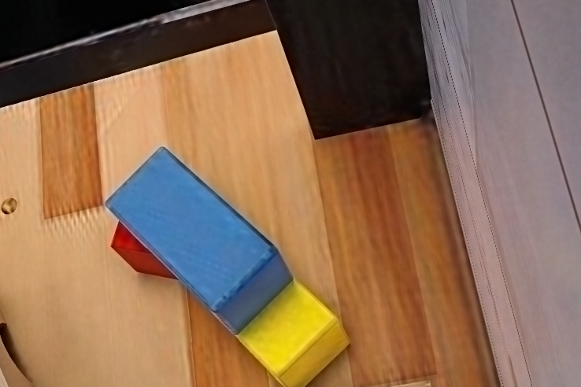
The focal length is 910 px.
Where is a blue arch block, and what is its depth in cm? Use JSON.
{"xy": [172, 230], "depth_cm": 30.8}
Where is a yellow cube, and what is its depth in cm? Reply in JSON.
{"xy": [296, 331], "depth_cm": 31.3}
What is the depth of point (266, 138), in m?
0.376
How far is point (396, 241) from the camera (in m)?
0.343
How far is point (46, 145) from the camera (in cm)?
41.2
